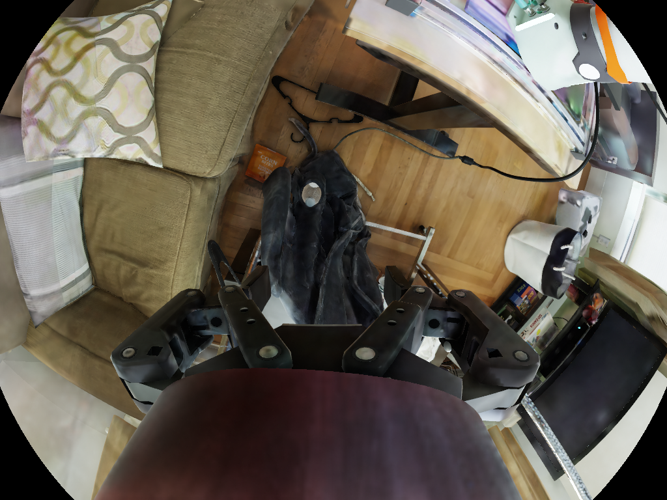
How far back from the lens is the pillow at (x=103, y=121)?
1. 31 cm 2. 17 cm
1. 31 cm
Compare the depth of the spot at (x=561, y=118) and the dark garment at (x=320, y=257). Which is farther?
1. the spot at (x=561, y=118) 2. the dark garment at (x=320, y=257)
2. the dark garment at (x=320, y=257)
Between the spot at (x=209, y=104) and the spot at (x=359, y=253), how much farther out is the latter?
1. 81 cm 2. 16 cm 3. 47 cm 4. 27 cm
3. 47 cm
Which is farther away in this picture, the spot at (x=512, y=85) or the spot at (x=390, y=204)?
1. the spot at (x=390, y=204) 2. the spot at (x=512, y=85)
1. the spot at (x=390, y=204)
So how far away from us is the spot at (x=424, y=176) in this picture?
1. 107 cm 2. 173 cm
1. 107 cm
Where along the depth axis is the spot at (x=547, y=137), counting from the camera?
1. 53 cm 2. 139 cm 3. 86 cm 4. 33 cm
4. 33 cm
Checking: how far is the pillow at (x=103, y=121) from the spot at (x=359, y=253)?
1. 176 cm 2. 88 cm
2. 88 cm
